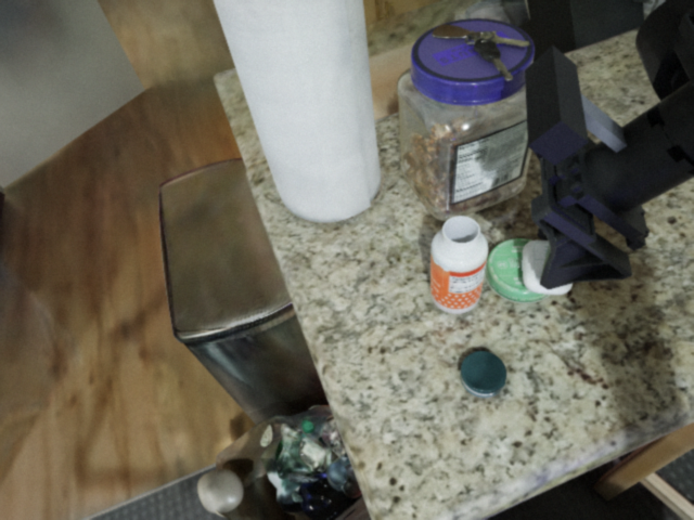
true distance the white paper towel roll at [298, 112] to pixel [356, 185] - 121 mm.
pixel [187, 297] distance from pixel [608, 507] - 1140 mm.
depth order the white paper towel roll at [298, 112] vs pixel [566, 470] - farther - The white paper towel roll at [298, 112].
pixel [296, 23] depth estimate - 383 mm.
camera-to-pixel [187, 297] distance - 921 mm.
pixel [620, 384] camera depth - 411 mm.
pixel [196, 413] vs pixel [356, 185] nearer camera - Pixel [356, 185].
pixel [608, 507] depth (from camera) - 1176 mm.
